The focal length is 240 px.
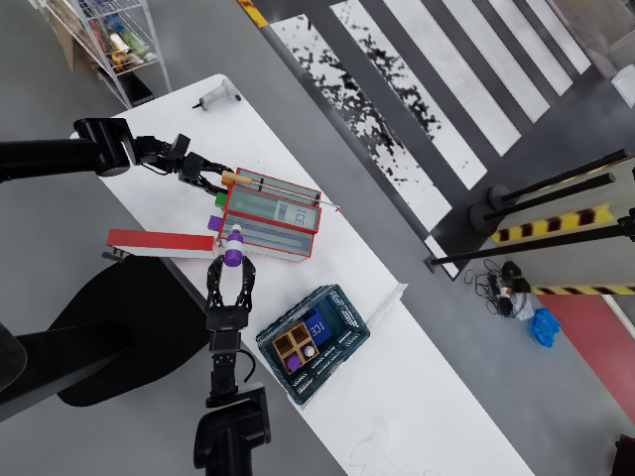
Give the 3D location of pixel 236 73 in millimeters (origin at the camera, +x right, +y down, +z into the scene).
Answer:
(-627, -1274, 1869)

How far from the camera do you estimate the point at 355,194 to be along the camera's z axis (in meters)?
1.97

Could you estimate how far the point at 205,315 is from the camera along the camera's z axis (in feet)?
3.95

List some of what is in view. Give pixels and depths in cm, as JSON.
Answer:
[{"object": "white wire rack", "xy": [158, 49], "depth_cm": 123.2}, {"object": "white divider bar", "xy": [402, 286], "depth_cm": 101.7}, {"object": "dark basket", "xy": [274, 331], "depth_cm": 71.1}, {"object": "scanner", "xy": [216, 94], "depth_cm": 91.1}]

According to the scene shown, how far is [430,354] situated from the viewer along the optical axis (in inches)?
41.64

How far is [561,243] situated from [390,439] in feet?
4.08

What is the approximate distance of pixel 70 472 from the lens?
113.5 centimetres

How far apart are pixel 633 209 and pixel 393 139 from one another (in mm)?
1573

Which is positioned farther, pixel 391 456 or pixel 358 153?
pixel 358 153

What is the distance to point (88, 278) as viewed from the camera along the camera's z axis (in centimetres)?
131.3

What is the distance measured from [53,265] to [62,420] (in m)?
0.77

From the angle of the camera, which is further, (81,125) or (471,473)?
(471,473)

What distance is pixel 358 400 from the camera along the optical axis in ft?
3.02

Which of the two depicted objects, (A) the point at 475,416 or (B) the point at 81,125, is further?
(A) the point at 475,416

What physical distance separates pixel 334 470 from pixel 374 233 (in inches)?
62.18

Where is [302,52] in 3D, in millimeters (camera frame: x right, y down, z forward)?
(-135, -1635, 2118)

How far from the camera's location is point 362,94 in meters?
2.23

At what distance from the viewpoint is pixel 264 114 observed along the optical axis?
73.53 inches
